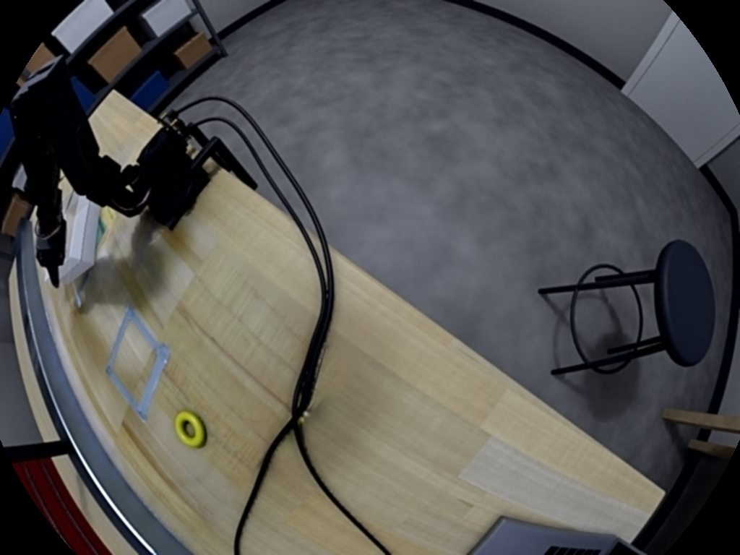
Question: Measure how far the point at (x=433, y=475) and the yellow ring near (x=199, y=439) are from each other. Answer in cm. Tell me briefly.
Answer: About 22.7 centimetres apart.

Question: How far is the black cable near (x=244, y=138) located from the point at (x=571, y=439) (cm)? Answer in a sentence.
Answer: The distance is about 46.1 centimetres.

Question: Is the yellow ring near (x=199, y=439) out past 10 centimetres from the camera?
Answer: Yes.

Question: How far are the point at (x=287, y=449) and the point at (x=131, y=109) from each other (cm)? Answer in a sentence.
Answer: I'd say 72.3 centimetres.

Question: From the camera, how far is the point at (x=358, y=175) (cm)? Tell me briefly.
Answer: 117.5 centimetres.

